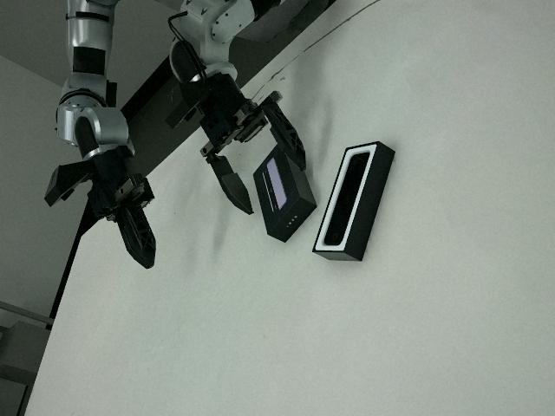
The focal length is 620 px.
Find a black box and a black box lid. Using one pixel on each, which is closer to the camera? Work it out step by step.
Black box: pixel (377, 183), depth ≈ 53.2 cm
Black box lid: pixel (287, 205), depth ≈ 61.3 cm
Depths: 53.2 < 61.3
Answer: black box
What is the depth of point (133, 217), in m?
0.710
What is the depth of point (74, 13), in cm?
88.1
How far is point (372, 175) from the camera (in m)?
0.529
